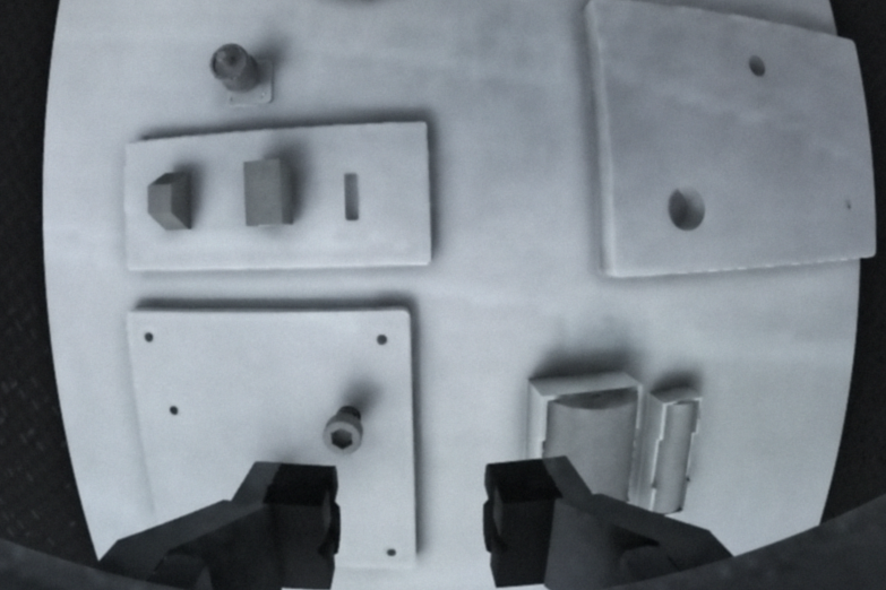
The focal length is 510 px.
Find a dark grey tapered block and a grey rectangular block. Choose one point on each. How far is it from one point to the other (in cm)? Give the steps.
Dark grey tapered block: pixel (173, 191), depth ~ 16.1 cm
Grey rectangular block: pixel (269, 185), depth ~ 15.8 cm
Offset across the image ~ 3.5 cm
Depth offset = 16.1 - 15.8 = 0.3 cm
Straight-line distance = sqrt(offset across the image**2 + depth offset**2) = sqrt(3.5**2 + 0.3**2) = 3.5 cm
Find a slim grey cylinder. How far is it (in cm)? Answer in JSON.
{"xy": [664, 500], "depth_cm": 16.7}
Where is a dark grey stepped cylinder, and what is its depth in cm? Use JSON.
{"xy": [232, 57], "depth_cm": 15.8}
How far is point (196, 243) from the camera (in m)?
0.18
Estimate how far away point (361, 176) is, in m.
0.17
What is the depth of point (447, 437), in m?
0.18
